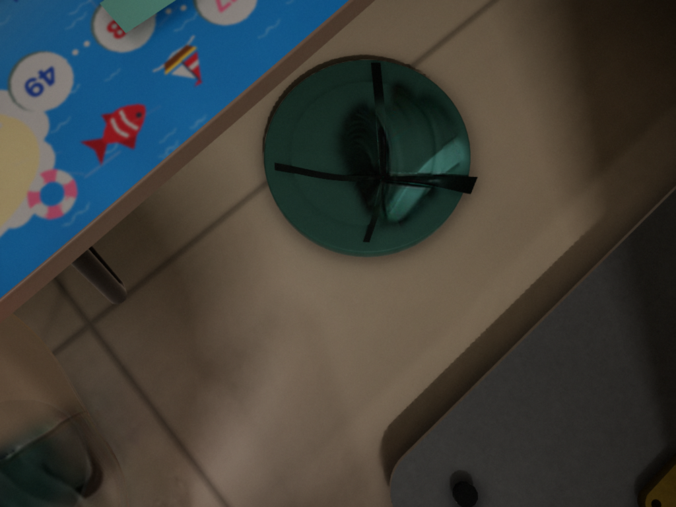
Quick one: point (67, 154) or the green disc at (363, 158), which is farther out from the camera?
1: point (67, 154)
2: the green disc at (363, 158)
2: the green disc at (363, 158)

Tell me the distance from the camera to point (563, 360).
1: 50 inches
2: 17 inches
3: 35 inches
4: 25 inches
2: 17 inches

In three-dimensional space, how far apart are the green disc at (363, 158) and point (380, 183)? Round it.
1 inch

is the camera less than 38 inches away from point (305, 215)
1: No
2: Yes
2: Yes

Judge whether point (552, 408) lies more than 40 inches away from the camera.
1: Yes
2: No
2: No

What is the direct line distance between point (305, 215) and point (67, 154)?
1: 24 inches
2: 12 inches
2: 12 inches

How far away does point (294, 145) sit from the point where this was shot?
1: 19 inches
2: 31 inches
1: 19 inches

How far away from the viewer does point (380, 183) sit?
1: 171 inches
2: 82 inches
3: 40 inches
4: 19 inches
4: 19 inches

